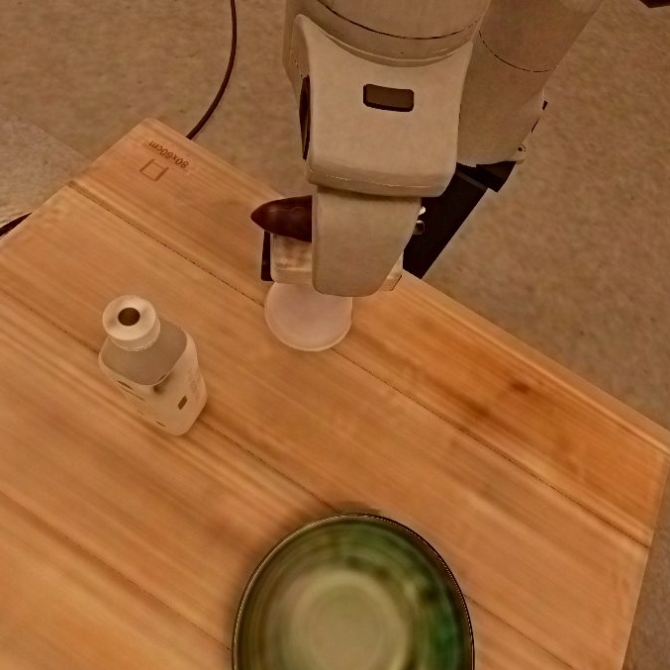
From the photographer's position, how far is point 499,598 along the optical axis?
46.1 centimetres

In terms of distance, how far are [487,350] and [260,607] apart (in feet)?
1.246

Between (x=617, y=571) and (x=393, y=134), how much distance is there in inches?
21.02

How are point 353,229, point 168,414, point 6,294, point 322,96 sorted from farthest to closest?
point 6,294 > point 168,414 > point 353,229 > point 322,96

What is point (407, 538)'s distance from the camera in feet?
1.390

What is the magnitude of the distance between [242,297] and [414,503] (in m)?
0.299

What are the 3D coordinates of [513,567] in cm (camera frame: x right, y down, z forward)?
(18.4, 24.1, 47.5)

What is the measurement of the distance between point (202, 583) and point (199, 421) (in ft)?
0.497

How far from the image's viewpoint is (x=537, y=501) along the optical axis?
0.508 m

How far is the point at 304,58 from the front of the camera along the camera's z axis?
0.193m

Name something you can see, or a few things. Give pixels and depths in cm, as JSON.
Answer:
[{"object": "translucent bottle", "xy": [170, 368], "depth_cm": 31.7}]

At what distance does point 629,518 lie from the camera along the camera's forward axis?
522 mm

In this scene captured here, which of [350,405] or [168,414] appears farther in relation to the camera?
[350,405]

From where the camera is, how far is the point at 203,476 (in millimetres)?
448

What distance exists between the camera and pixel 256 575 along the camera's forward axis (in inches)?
15.07

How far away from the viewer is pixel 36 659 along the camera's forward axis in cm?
36.7

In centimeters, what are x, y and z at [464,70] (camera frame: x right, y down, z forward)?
(5.5, -11.3, 19.8)

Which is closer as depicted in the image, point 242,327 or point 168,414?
point 168,414
